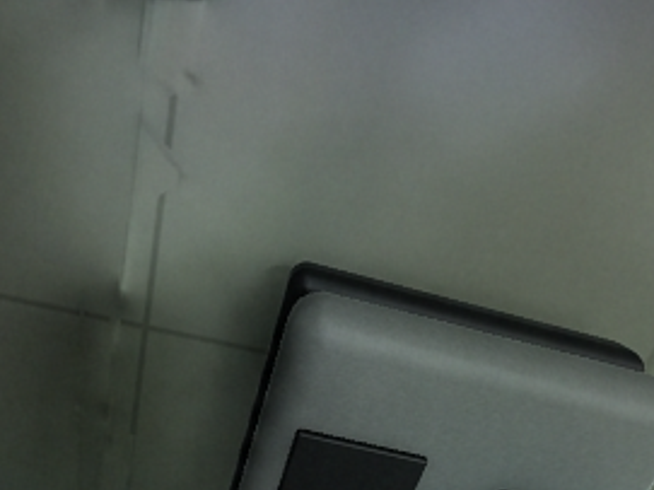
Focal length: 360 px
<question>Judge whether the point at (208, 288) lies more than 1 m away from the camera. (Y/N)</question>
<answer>N.</answer>
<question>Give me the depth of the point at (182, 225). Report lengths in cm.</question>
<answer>49.8</answer>
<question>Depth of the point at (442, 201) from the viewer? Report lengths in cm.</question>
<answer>52.6</answer>
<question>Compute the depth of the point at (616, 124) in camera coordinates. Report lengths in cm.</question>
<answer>52.3</answer>
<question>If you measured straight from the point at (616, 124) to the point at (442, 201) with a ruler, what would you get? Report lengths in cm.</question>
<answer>23.9</answer>
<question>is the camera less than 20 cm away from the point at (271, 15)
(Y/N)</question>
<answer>N.</answer>
